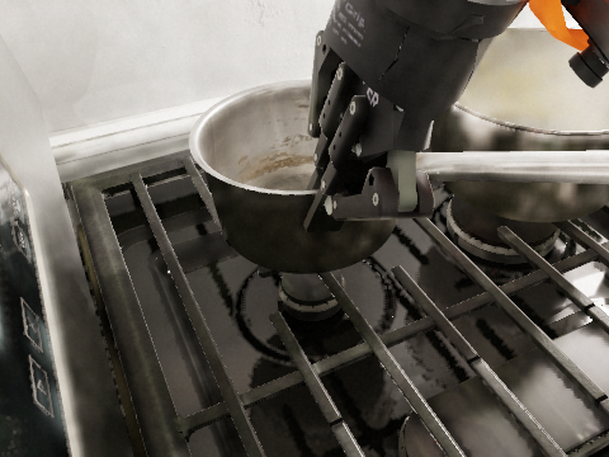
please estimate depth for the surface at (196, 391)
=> 434 mm
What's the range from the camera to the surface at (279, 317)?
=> 426 mm
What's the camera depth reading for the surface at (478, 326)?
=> 489 mm
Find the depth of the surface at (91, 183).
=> 565 mm
